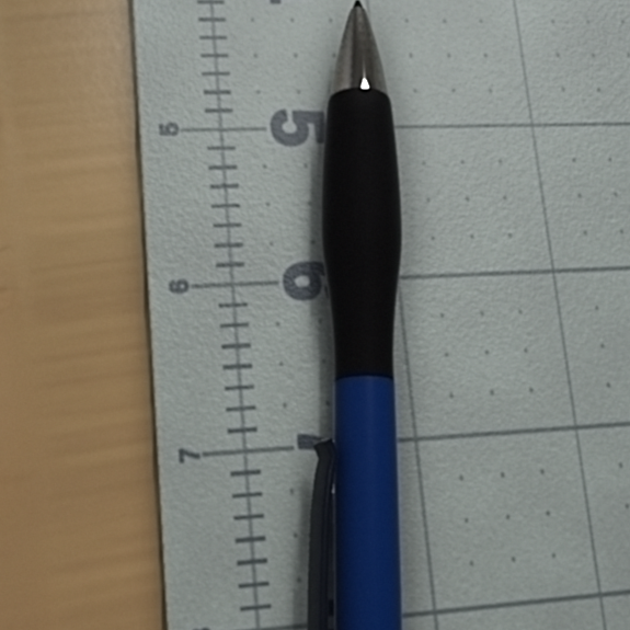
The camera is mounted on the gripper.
point-to-point distance the spot at pixel (553, 109)–the pen near (359, 355) (millimetres): 58
distance from the spot at pixel (104, 198) to the spot at pixel (79, 528) (millimetres): 50
the pen near (359, 355) range from camera (millimetres): 146
straight-line distance the spot at pixel (1, 127) to the spot at pixel (59, 322) (millimetres): 32
the spot at pixel (104, 198) z distance from camera (millimetres): 163
distance from camera to the spot at pixel (79, 528) (millimetres): 148
